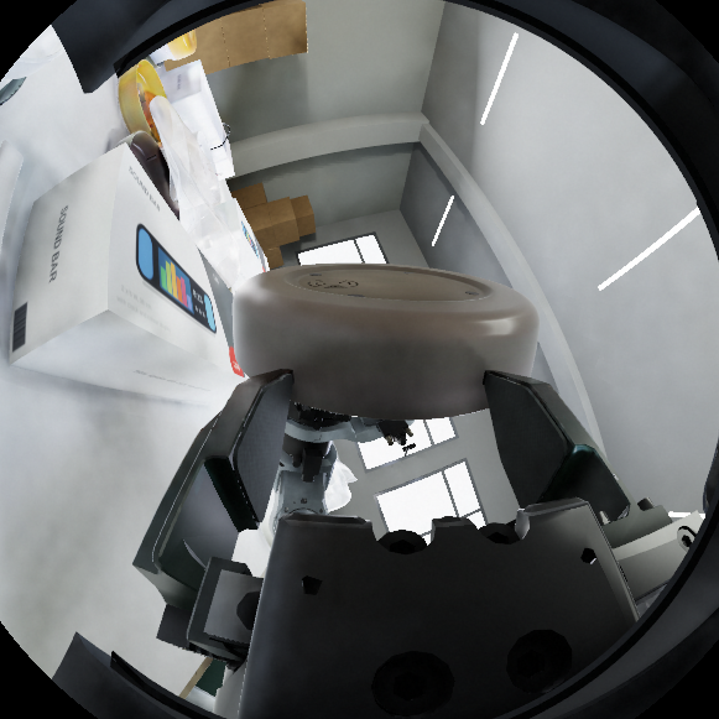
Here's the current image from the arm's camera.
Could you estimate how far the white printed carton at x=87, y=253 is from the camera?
12.1 cm

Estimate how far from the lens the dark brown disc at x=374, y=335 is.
9.8 cm

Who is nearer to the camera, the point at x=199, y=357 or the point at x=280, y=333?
The point at x=280, y=333

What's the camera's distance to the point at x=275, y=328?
11.0 cm

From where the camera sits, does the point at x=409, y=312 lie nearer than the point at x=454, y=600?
No

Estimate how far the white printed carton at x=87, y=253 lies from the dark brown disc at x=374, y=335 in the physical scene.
16.7 cm

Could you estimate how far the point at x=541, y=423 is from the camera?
6.7 cm

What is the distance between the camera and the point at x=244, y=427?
6.5 cm

